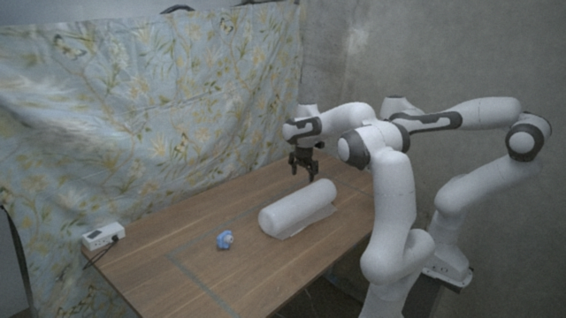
the surface at 457,94 observed depth: 1.9 meters
depth of the white power strip box at 94,243: 1.5 meters
depth reading for the surface at 432,121: 1.4 meters
depth at the surface at 191,215: 1.8 meters
nearer of the surface at 88,118 and the surface at 296,59: The surface at 88,118
the surface at 311,316 vs the surface at 174,45 nearer: The surface at 174,45
